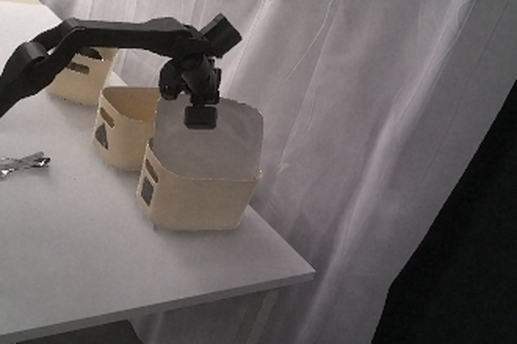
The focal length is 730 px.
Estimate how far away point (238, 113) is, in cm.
153.7
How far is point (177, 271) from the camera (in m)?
1.448
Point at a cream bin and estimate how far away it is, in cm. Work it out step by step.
Position in the image: (168, 191)
Edge pixels: (139, 178), (245, 208)
Span in pixels = sqrt((245 - 139)^2 + (208 - 178)^2) = 110 px
True span ≈ 24.3 cm
Depth = focal length * true span / span in pixels = 730 * 24.3 / 110 = 161.3 cm
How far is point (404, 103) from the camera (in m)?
1.478
